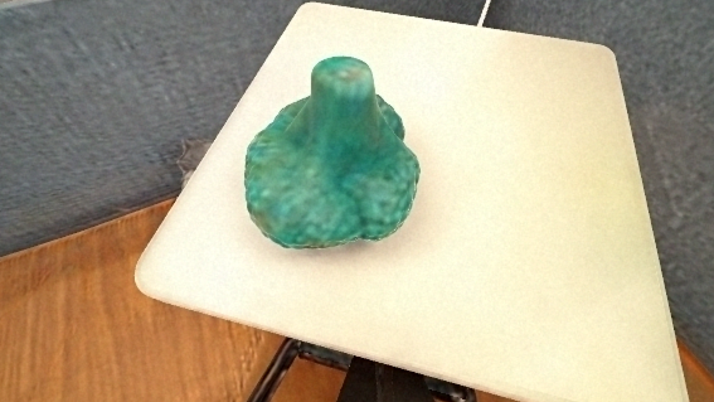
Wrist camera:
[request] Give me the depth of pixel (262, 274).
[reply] 0.093 m
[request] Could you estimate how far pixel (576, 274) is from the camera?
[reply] 0.091 m
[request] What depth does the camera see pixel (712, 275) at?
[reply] 0.156 m
